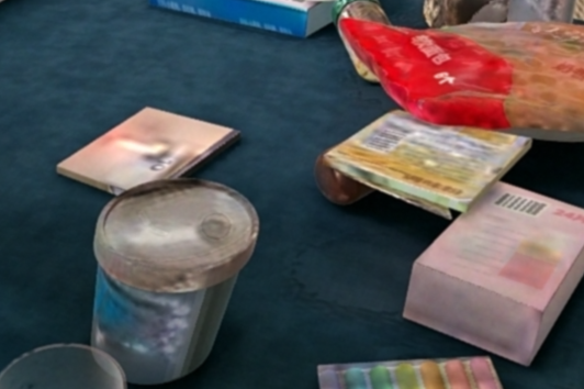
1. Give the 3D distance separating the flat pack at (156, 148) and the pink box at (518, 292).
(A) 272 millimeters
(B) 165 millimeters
(A)
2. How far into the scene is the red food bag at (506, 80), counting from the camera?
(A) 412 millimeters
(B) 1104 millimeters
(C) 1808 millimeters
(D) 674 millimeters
(D)
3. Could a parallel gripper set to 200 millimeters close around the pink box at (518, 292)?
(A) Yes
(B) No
(A)
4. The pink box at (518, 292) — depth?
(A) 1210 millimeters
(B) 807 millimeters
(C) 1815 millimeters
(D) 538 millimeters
(D)
